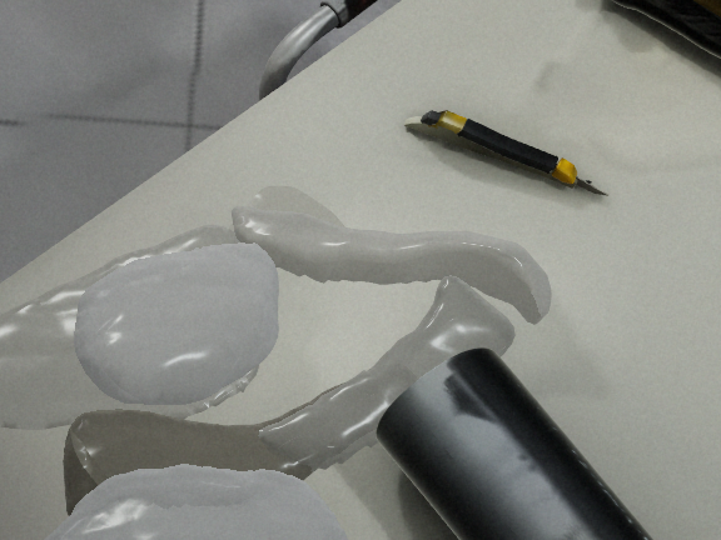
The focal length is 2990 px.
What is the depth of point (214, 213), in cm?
248.7
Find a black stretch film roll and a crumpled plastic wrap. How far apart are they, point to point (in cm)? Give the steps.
Black stretch film roll: pixel (451, 429), depth ≈ 227.4 cm
Crumpled plastic wrap: pixel (102, 364), depth ≈ 229.9 cm
Gap in the image plane ≈ 27.3 cm
Depth gap = 229.9 − 227.4 = 2.5 cm
Straight-line distance = √(gap in the image plane² + depth gap²) = √(27.3² + 2.5²) = 27.4 cm
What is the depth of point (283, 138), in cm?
253.5
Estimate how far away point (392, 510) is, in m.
2.343
